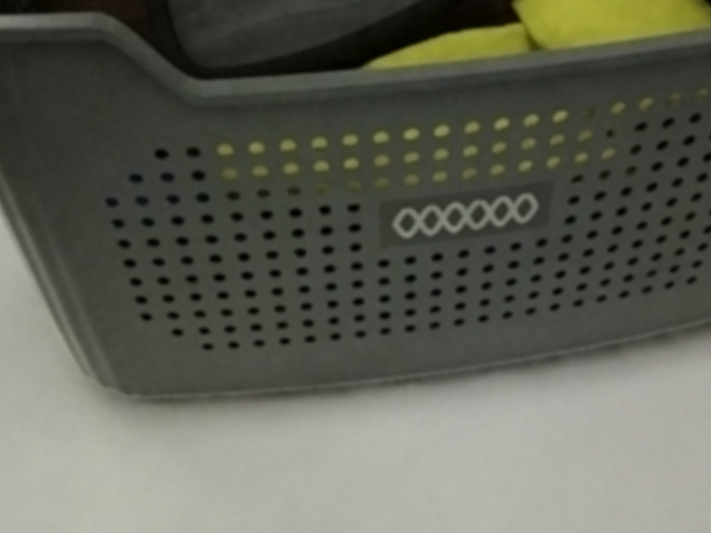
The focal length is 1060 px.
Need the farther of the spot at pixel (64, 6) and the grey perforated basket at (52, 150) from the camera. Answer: The spot at pixel (64, 6).
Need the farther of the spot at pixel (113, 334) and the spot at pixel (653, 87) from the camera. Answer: The spot at pixel (113, 334).
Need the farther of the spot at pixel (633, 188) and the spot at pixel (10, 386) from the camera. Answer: The spot at pixel (10, 386).
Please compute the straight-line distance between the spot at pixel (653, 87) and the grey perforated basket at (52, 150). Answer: 7.8 inches.
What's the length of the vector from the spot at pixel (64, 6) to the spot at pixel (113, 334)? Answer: 5.5 inches.
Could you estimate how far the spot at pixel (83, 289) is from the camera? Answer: 15.8 inches.
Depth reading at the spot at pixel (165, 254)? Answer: 15.2 inches.
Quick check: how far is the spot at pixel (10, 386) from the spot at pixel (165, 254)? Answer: 5.1 inches.
